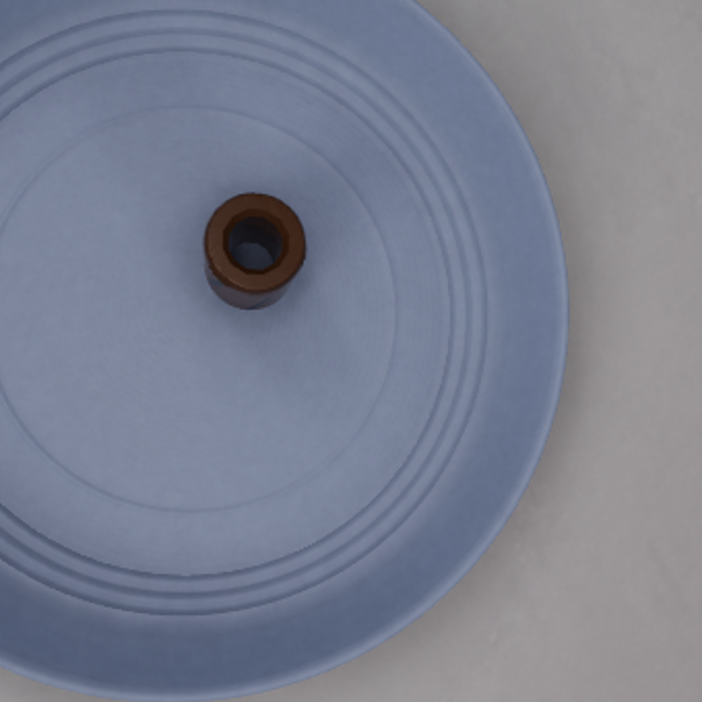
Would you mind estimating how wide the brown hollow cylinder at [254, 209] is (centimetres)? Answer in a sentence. I'd estimate 2.6 cm.
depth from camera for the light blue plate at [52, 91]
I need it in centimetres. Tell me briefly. 20.9 cm or so.
